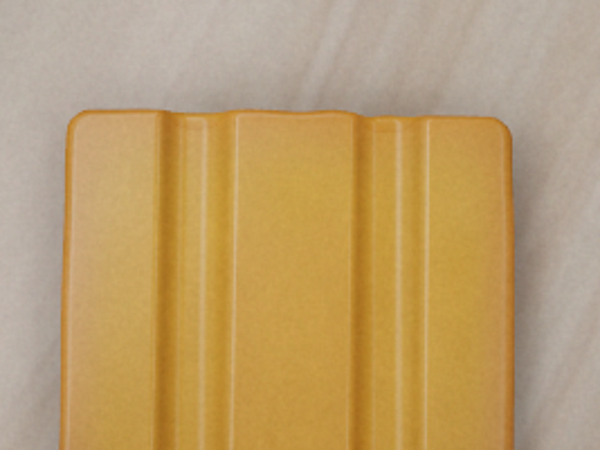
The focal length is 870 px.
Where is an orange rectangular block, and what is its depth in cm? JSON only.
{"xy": [360, 419], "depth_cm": 13.5}
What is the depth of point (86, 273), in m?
0.133
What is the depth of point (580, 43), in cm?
16.7
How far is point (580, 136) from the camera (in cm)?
16.6
